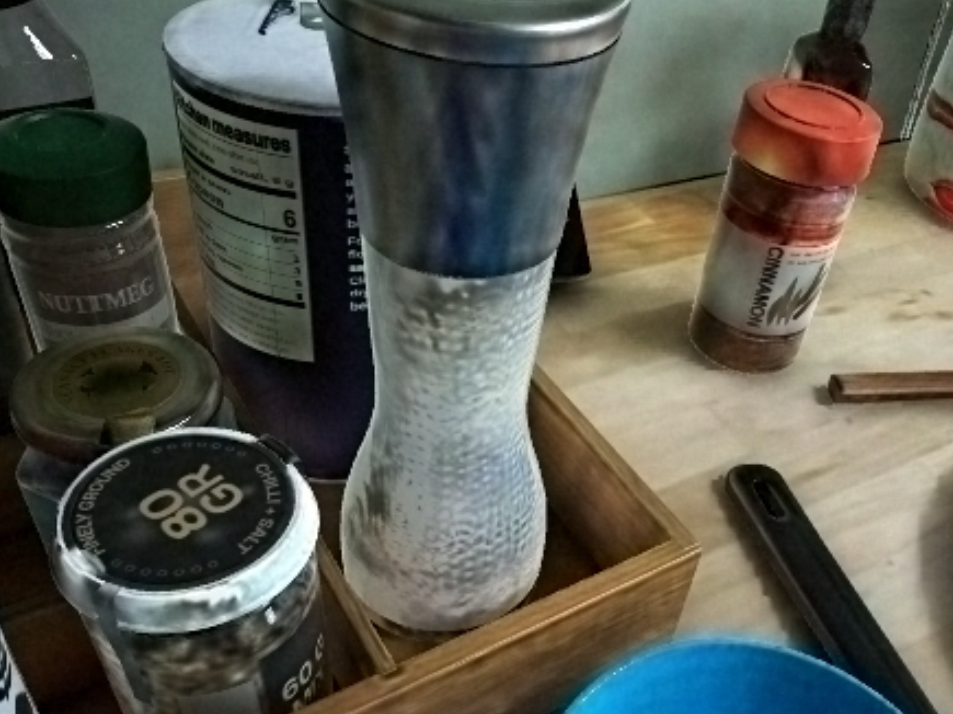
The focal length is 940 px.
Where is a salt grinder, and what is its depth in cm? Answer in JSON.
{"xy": [454, 491], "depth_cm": 25.8}
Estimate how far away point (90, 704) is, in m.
0.259
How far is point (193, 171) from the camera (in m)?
0.267
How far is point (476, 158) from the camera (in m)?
0.189
